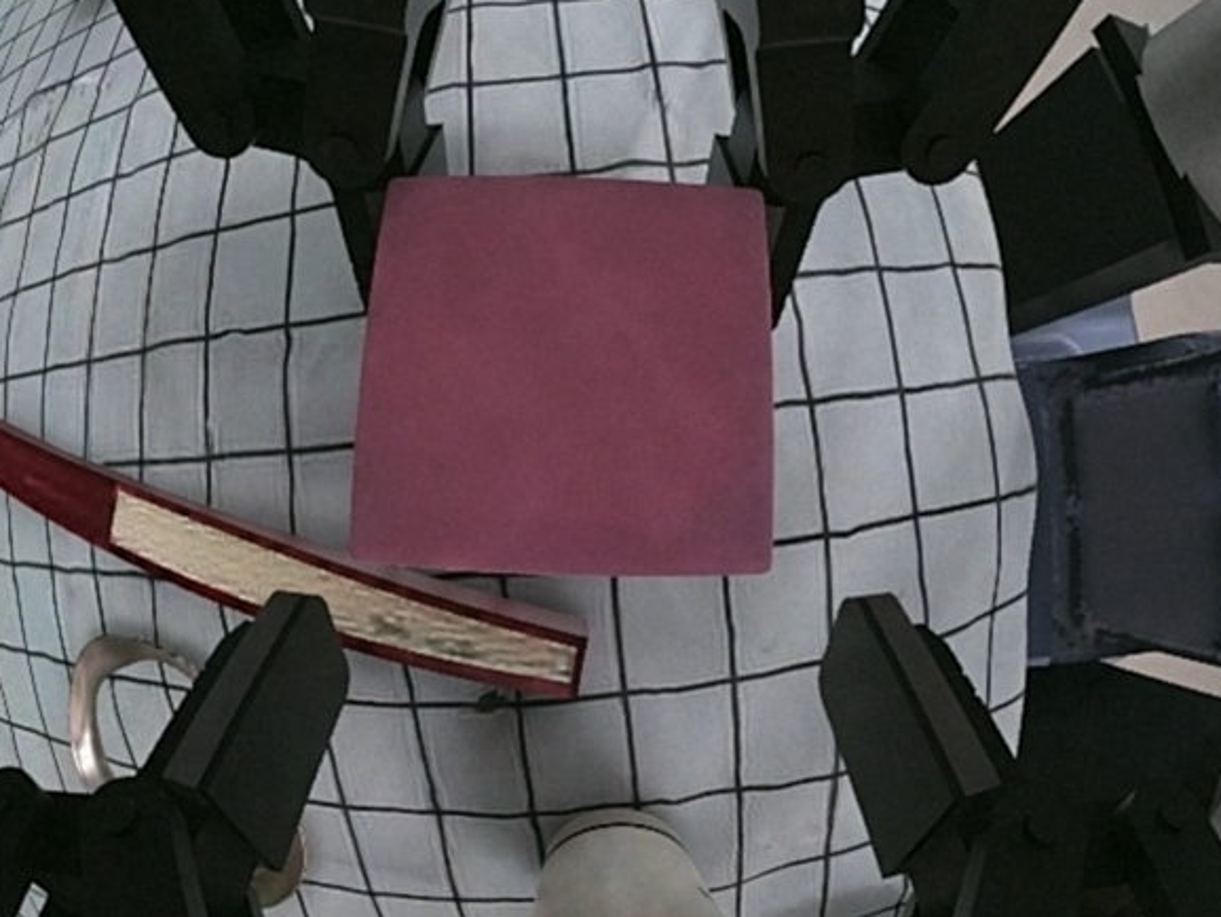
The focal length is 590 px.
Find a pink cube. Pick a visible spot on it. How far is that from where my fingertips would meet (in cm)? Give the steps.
Where the fingertips would meet: pixel (581, 638), depth ≈ 8.3 cm
Pink cube: pixel (639, 317), depth ≈ 6.9 cm
Forward = object depth - fingertip depth = 6.9 - 8.3 = -1.4 cm
Right of the fingertips ≈ 0.7 cm
Down from the fingertips ≈ -4.6 cm
Total distance = sqrt(forward^2 + right^2 + down^2) = sqrt((-1.4)^2 + 0.7^2 + (-4.6)^2) = 4.9 cm
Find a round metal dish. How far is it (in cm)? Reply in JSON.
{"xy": [100, 658], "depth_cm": 17.4}
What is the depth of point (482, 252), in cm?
7.0
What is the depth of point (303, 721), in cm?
6.5
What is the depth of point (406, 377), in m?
0.067
